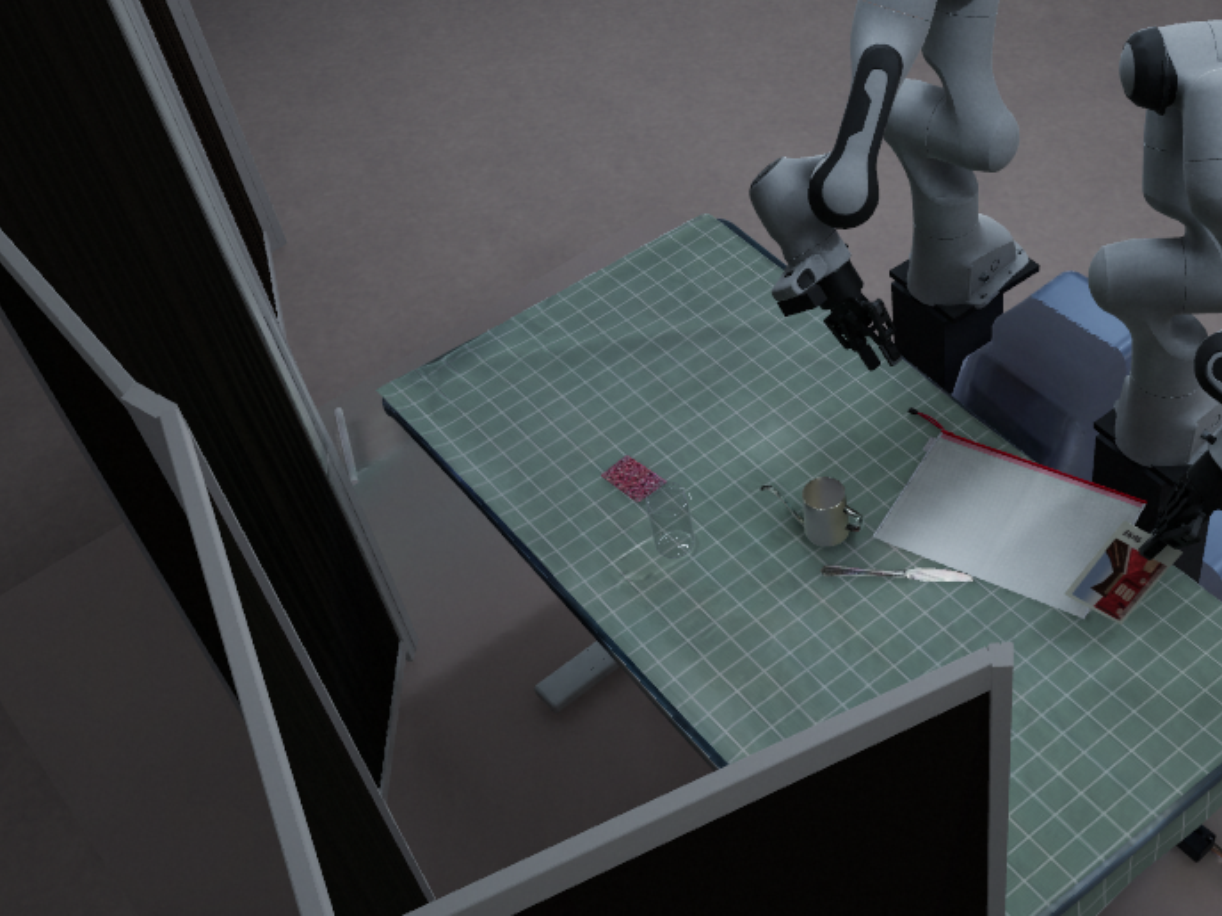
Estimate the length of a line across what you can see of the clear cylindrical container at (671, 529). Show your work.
Real size: about 11.2 cm
Edges: (663, 487), (677, 558)
Size in pixels = sqrt((677 - 663)^2 + (558 - 487)^2) = 72 px
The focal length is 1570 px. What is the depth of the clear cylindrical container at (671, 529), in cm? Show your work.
Distance = focal length * real size / size in pixels = 1570 * 11.2 / 72 = 244.2 cm
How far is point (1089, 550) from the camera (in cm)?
233.2
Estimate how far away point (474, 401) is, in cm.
263.1
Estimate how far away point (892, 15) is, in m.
2.209
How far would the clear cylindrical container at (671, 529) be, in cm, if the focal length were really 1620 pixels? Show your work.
Distance = focal length * real size / size in pixels = 1620 * 11.2 / 72 = 252.0 cm
